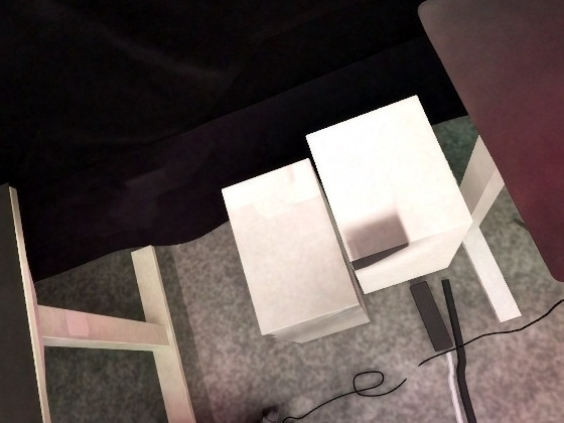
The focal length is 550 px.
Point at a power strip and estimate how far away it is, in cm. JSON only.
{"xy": [421, 297], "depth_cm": 168.1}
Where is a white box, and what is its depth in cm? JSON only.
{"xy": [395, 217], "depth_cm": 119.8}
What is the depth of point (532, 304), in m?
1.632
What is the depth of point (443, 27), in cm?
109.5
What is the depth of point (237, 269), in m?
1.874
